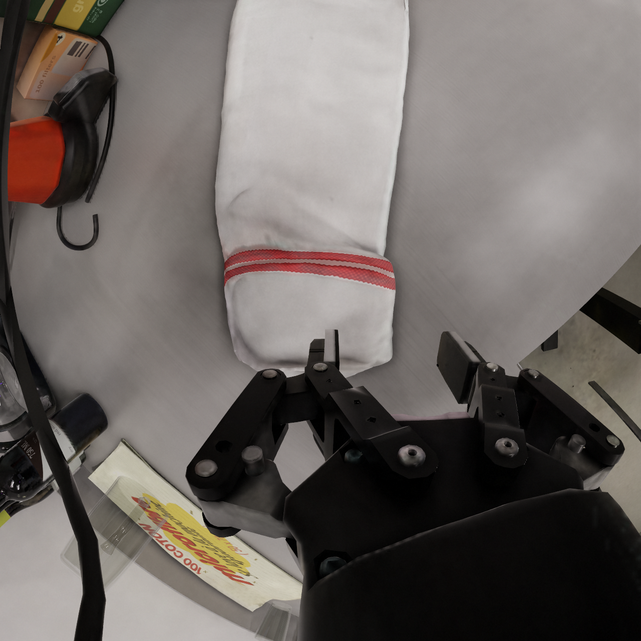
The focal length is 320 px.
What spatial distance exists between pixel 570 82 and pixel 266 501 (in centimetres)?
33.5

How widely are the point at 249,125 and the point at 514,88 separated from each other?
8.45 inches

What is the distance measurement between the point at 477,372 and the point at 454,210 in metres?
0.151

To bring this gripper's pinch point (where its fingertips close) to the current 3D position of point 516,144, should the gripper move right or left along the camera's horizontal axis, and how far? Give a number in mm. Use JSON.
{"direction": "right", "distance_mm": 115}

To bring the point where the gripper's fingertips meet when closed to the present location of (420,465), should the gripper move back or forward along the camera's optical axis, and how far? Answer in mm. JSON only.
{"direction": "back", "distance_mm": 103}

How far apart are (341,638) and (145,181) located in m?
0.351

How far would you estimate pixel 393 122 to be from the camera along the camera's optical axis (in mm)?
199

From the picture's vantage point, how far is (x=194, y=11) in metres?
0.192

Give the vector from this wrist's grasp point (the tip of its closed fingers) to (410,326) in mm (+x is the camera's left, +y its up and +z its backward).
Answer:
(-39, 7, -93)

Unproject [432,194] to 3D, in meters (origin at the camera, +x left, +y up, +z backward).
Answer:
(-0.085, 0.096, -0.220)

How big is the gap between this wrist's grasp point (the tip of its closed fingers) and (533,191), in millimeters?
176

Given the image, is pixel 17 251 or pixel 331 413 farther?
pixel 17 251

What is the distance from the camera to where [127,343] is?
34.8 cm

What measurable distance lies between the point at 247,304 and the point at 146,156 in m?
0.186

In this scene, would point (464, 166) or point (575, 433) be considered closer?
point (575, 433)

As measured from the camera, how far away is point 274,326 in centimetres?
27.3

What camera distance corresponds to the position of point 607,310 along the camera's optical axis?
553 millimetres

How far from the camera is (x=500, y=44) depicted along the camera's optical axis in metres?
0.158

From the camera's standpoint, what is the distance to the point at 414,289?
0.819ft

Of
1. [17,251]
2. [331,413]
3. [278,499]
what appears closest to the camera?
[278,499]

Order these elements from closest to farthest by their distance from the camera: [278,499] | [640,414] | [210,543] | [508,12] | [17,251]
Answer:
1. [278,499]
2. [508,12]
3. [17,251]
4. [210,543]
5. [640,414]

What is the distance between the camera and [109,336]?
1.162ft

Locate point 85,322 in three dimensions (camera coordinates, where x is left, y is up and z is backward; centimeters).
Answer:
(32.4, -0.3, -35.9)

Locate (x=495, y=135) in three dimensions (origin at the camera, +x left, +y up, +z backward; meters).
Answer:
(-0.133, 0.141, -0.190)

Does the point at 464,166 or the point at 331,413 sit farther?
the point at 464,166

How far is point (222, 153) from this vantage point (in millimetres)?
230

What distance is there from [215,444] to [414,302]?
0.209 m
